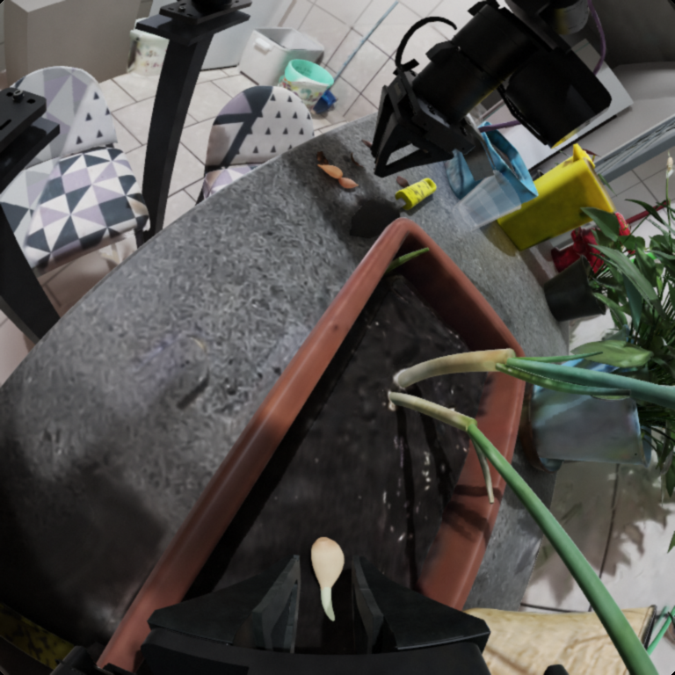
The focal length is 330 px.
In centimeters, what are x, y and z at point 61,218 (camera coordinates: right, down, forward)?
(-50.9, -22.0, 42.5)

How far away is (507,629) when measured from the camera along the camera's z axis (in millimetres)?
189

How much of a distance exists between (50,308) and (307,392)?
50.7 centimetres

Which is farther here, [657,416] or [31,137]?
[657,416]

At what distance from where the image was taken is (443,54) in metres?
0.182

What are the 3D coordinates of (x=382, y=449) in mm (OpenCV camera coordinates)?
(24, 59, 165)

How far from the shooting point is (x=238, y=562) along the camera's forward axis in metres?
0.110

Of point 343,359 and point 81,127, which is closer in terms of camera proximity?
point 343,359

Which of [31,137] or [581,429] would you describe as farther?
[581,429]

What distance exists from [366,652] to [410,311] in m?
0.184

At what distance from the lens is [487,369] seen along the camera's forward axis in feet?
0.448

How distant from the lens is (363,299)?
0.480ft

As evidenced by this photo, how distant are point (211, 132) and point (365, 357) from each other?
2.276 ft

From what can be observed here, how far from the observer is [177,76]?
400mm

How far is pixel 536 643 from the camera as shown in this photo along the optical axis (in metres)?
0.152

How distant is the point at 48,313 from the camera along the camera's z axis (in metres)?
0.369

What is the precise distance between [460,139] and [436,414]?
0.741 feet
